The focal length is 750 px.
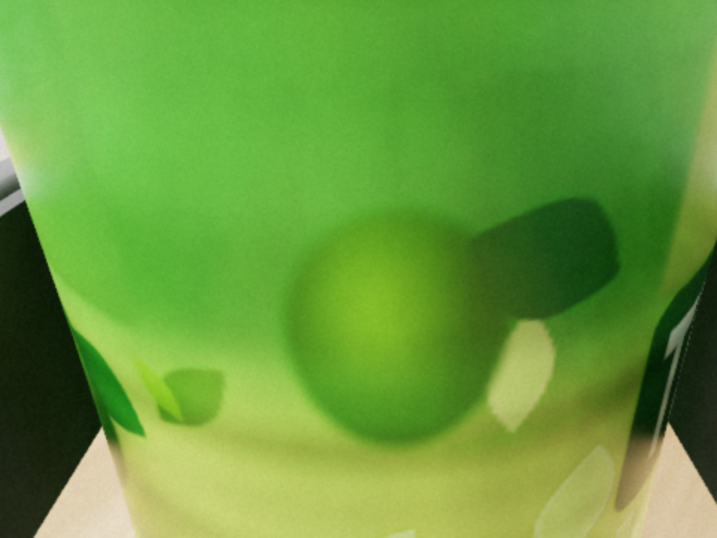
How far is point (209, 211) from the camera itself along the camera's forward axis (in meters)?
0.042

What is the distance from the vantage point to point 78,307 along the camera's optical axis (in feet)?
0.184

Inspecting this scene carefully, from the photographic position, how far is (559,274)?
0.044 meters

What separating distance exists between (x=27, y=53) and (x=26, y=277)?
0.030 meters

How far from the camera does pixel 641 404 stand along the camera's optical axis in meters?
0.058

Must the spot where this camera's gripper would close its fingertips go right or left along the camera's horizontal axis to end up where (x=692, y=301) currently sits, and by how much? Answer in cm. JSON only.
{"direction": "right", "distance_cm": 2.2}

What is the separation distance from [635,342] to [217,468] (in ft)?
0.103

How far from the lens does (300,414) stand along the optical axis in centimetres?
4.9

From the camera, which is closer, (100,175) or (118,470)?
(100,175)

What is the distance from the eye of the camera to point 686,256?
51 mm

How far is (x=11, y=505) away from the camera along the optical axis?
0.212 ft

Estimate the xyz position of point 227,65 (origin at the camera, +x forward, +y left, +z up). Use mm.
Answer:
(36, 6, 10)

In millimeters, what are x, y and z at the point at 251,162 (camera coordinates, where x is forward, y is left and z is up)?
(39, 6, 6)

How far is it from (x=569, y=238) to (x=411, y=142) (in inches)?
0.46

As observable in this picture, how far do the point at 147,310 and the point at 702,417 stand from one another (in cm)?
5.3

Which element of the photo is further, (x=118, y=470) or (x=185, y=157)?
(x=118, y=470)

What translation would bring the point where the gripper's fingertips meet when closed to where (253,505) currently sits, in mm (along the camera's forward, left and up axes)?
(-39, 12, -21)

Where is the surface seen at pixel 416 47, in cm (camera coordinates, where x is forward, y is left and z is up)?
(3.5, -0.3, 1.0)

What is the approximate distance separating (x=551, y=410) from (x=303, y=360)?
1.8 cm

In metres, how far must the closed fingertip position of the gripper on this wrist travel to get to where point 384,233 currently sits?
0.055

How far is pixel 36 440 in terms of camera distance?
2.72 inches

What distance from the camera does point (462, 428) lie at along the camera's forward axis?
0.049m

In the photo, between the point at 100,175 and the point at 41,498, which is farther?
the point at 41,498
